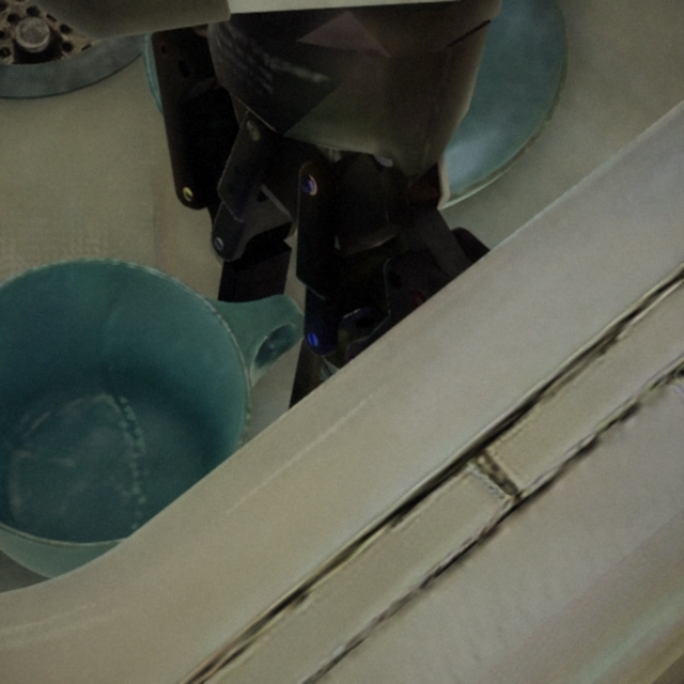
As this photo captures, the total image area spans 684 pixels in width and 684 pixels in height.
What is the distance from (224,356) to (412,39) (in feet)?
0.508

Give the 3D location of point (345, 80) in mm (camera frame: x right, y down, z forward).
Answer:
(1, -67, 525)

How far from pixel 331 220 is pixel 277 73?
0.197 ft

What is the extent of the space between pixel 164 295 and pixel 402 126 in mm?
133

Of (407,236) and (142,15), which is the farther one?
(407,236)

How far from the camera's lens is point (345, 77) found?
1.720 feet

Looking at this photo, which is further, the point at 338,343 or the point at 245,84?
the point at 338,343

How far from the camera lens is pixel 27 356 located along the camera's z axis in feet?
2.179

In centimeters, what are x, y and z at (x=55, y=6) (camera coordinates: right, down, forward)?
(-5.2, -6.0, 37.1)

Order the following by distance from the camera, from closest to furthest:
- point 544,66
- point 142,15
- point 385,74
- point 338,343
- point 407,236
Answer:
point 142,15, point 385,74, point 407,236, point 338,343, point 544,66

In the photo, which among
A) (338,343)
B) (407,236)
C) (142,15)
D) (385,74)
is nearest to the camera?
(142,15)

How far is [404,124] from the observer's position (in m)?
0.539

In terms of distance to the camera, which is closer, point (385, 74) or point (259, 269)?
point (385, 74)

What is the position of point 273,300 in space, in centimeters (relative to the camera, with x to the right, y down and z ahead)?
(-2.1, -1.3, 63.3)

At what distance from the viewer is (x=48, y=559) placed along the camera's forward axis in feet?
1.988

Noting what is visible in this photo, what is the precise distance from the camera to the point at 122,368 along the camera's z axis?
0.679 meters

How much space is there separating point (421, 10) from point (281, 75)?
43 mm

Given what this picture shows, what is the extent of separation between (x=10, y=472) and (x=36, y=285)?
0.216 ft

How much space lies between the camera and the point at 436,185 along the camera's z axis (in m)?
0.562

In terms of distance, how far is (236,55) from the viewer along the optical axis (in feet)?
1.777

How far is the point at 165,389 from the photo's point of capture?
67.8 centimetres

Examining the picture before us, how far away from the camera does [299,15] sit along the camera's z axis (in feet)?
1.691

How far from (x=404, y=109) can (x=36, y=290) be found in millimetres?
161
